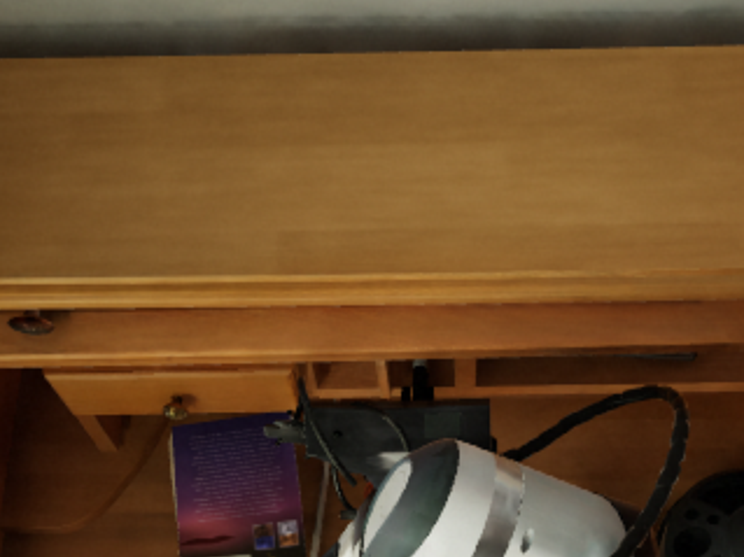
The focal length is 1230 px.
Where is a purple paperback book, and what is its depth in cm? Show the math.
Location: (218, 499)
Edge pixels: (177, 517), (300, 505)
Size in the image = sqrt((300 - 177)^2 + (517 - 505)^2) = 124 px
Physical size: about 10.7 cm
Depth = focal length * physical size / size in the image = 1230 * 10.7 / 124 = 106.1 cm
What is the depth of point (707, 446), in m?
1.215
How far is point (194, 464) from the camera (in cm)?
109.5
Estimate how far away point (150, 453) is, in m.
1.224
